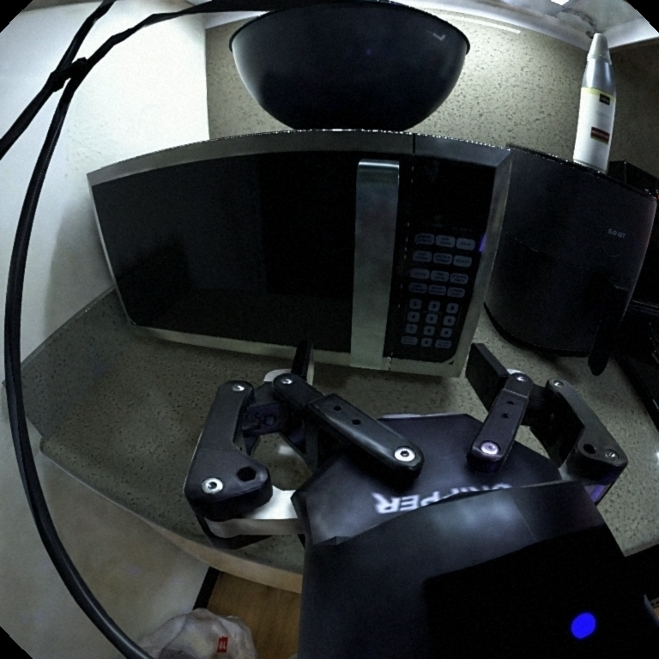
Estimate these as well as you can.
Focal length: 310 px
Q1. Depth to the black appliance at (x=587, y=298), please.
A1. 32.9 centimeters

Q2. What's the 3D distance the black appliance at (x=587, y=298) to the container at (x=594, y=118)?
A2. 25.7 centimeters

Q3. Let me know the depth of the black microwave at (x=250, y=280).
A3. 30.9 centimeters

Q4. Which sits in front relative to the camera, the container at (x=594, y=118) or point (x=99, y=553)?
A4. the container at (x=594, y=118)

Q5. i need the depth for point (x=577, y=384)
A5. 34.7 centimeters

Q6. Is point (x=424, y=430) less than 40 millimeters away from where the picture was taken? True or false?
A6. false

